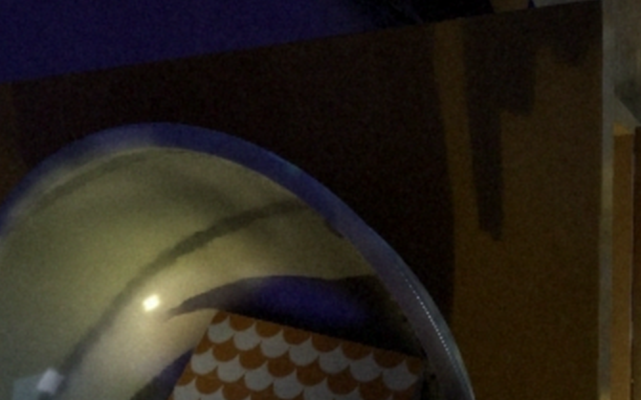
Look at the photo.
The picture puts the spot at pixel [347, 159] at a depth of 228 millimetres.
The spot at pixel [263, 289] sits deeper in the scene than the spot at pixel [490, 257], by 47 millimetres.
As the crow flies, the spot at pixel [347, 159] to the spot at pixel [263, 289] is 62 millimetres.
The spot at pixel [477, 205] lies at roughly 202 millimetres from the camera.
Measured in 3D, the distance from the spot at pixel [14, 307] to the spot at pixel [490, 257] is 165 millimetres.
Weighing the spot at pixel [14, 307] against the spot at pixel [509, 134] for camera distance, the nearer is the spot at pixel [509, 134].
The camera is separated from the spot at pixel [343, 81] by 228 millimetres.
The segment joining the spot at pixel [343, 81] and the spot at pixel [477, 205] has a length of 67 millimetres.
